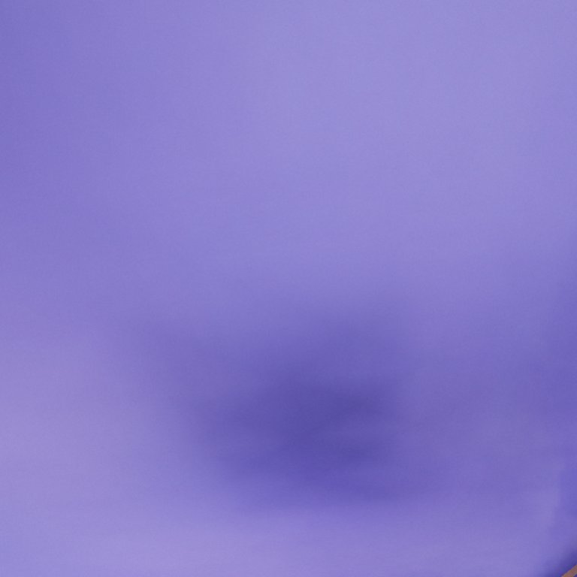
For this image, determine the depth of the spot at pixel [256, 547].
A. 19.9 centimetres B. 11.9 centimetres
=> A
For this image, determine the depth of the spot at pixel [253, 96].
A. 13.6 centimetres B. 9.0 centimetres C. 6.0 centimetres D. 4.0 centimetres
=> C
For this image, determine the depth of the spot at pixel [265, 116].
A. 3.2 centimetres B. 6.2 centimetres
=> B
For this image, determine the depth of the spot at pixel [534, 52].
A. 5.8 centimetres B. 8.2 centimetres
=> A
